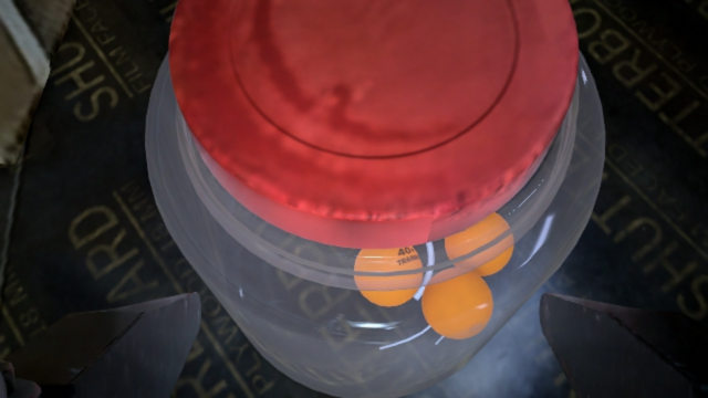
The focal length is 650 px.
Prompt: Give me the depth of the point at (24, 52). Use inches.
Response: 17.3 inches

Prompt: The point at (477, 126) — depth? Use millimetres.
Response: 186 millimetres

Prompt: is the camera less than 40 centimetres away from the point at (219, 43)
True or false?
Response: True

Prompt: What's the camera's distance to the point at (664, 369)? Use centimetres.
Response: 8.0 centimetres

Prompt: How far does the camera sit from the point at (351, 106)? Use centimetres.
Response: 19.0 centimetres

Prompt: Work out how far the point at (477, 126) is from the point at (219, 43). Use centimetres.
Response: 8.2 centimetres

